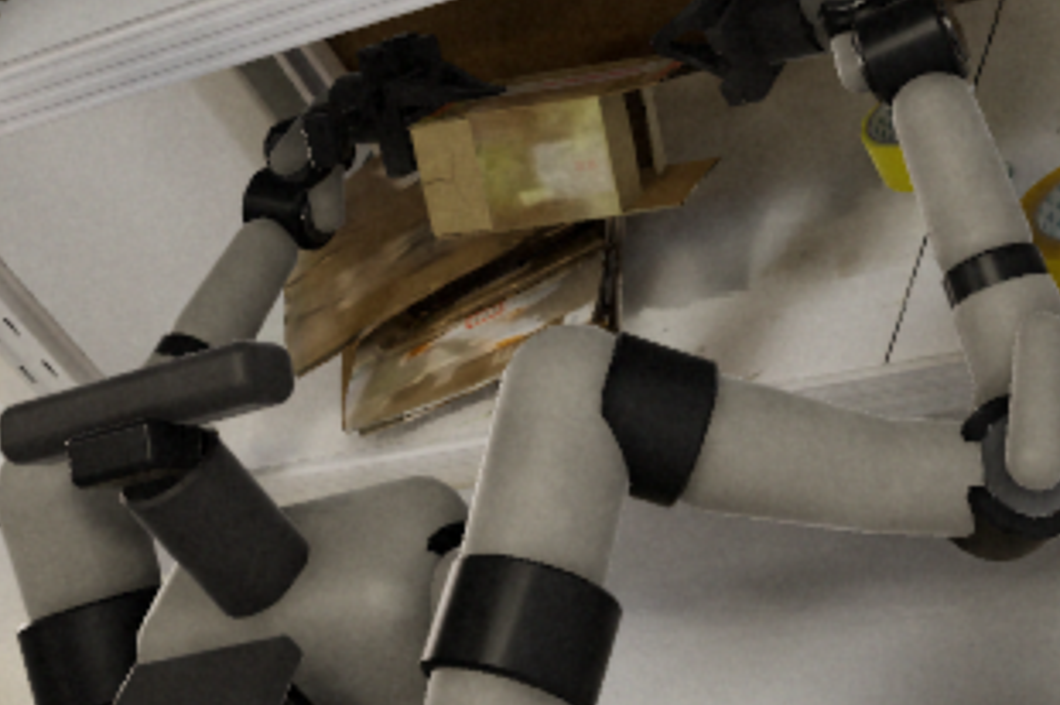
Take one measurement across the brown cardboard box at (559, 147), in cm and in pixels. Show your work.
Actual span ≈ 18.6 cm
Opposite edges: (417, 169), (659, 132)
Span in pixels = √((659 − 417)² + (169 − 132)²) = 245 px
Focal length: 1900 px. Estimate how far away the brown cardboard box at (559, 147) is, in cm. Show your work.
Distance = focal length × actual span ÷ span in pixels = 1900 × 18.6 ÷ 245 = 144.2 cm
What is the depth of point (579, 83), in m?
1.415
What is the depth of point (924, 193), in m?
1.171
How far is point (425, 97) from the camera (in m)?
1.436
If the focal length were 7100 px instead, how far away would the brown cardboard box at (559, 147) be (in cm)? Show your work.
Distance = focal length × actual span ÷ span in pixels = 7100 × 18.6 ÷ 245 = 539.0 cm
